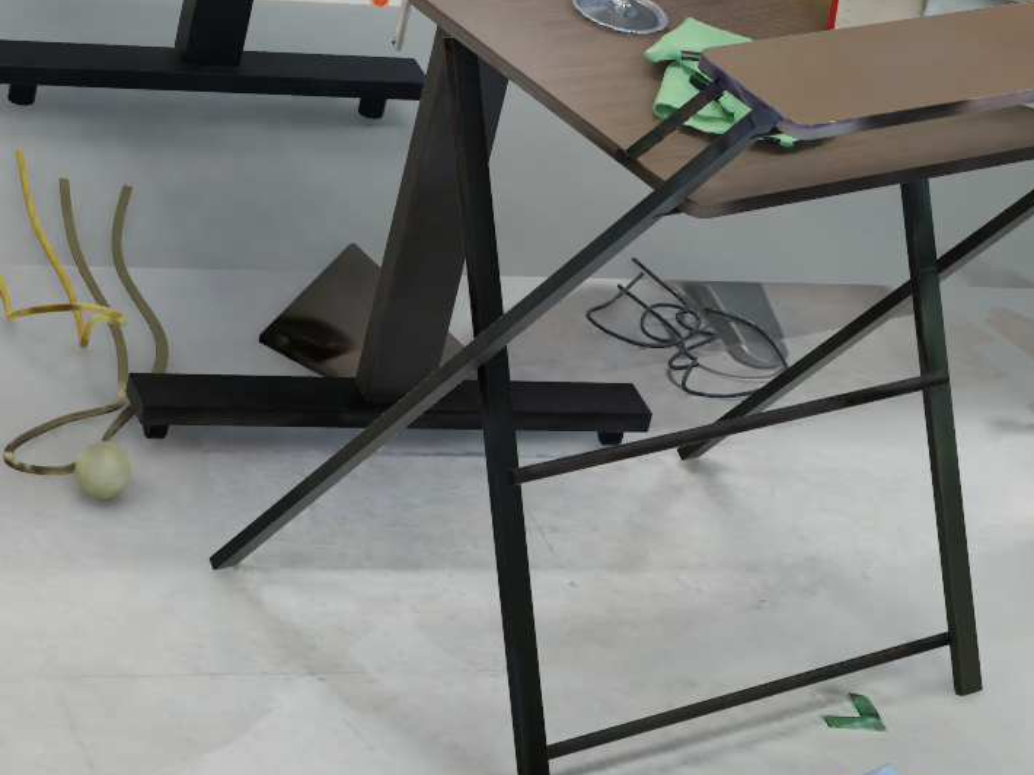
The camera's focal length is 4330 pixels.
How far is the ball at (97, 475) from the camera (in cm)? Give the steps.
Physical size: about 5.9 cm
Opposite edges: (83, 490), (123, 450)
Apparent size = sqrt((123 - 83)^2 + (490 - 450)^2) = 57 px
Depth = focal length * physical size / apparent size = 4330 * 5.9 / 57 = 448.2 cm
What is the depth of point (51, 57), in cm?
537.3
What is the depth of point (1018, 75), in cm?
405.7
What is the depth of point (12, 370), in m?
4.804
